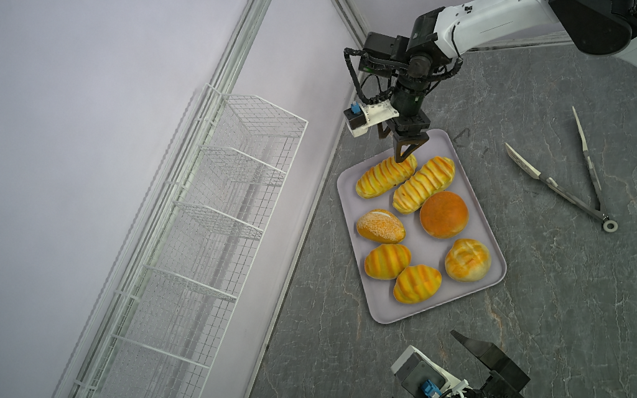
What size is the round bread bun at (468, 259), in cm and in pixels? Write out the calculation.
Actual size: about 8.3 cm
Endpoints: (458, 281), (478, 240)
Size in pixels = sqrt((478 - 458)^2 + (281 - 240)^2) = 46 px
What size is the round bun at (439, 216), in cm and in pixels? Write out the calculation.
Actual size: about 9.2 cm
Endpoints: (422, 225), (465, 204)
Size in pixels = sqrt((465 - 422)^2 + (225 - 204)^2) = 48 px
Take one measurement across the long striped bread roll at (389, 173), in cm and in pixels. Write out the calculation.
Actual size: about 14.6 cm
Endpoints: (357, 192), (415, 158)
Size in pixels = sqrt((415 - 357)^2 + (192 - 158)^2) = 67 px
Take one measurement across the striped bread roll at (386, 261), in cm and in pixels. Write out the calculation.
Actual size: about 9.1 cm
Endpoints: (364, 261), (411, 261)
Size in pixels = 411 - 364 = 47 px
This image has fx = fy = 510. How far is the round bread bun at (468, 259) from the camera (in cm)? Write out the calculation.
Distance = focal length * actual size / size in pixels = 510 * 8.3 / 46 = 92.0 cm
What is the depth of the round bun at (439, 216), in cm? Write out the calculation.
Distance = focal length * actual size / size in pixels = 510 * 9.2 / 48 = 97.8 cm
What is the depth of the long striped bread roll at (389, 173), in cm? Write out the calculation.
Distance = focal length * actual size / size in pixels = 510 * 14.6 / 67 = 111.1 cm
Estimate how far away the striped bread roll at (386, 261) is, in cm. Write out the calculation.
Distance = focal length * actual size / size in pixels = 510 * 9.1 / 47 = 98.7 cm
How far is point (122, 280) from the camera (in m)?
0.792
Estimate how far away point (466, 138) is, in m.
1.083
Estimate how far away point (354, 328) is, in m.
1.002
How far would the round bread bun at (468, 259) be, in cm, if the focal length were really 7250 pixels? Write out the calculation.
Distance = focal length * actual size / size in pixels = 7250 * 8.3 / 46 = 1308.2 cm
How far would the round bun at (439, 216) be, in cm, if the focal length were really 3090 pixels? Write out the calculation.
Distance = focal length * actual size / size in pixels = 3090 * 9.2 / 48 = 592.2 cm
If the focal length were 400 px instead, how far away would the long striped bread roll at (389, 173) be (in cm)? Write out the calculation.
Distance = focal length * actual size / size in pixels = 400 * 14.6 / 67 = 87.2 cm
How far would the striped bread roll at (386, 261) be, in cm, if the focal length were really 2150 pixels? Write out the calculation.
Distance = focal length * actual size / size in pixels = 2150 * 9.1 / 47 = 416.3 cm
